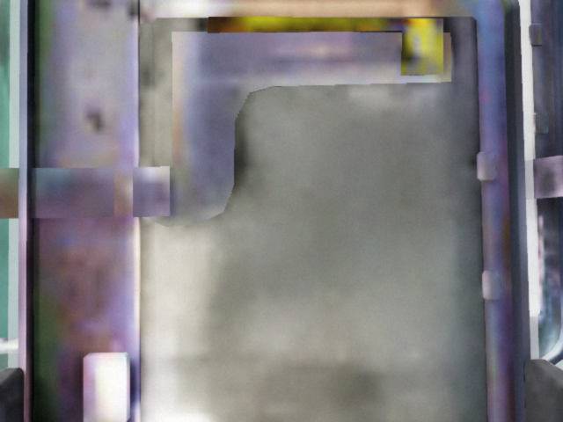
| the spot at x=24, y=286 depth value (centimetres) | 10.8 |
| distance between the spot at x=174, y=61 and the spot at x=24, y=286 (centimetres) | 4.8 |
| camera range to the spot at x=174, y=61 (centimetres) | 11.3 |
